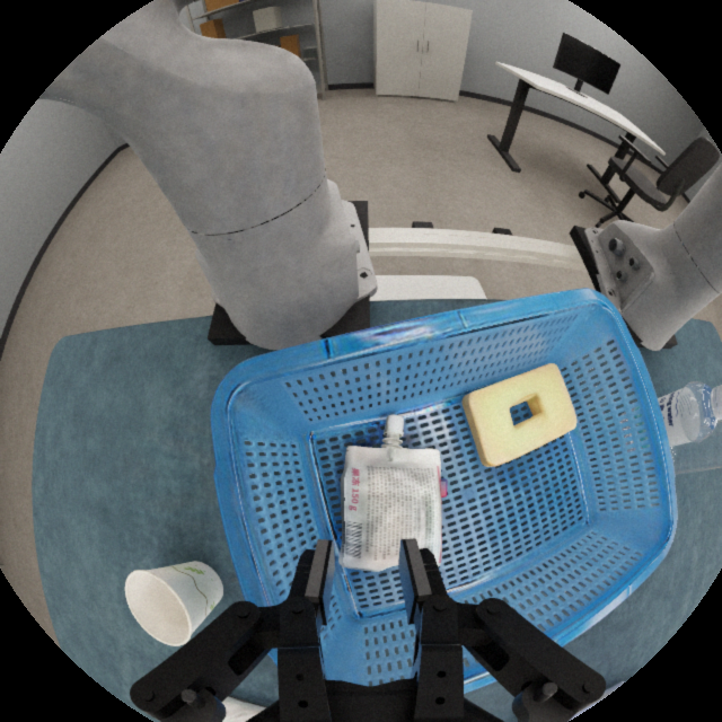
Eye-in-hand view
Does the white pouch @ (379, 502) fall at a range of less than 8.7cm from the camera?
No.
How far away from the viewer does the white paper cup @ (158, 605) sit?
Somewhere near 14.5cm.
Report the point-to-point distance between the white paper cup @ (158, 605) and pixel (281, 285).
About 31.1cm.
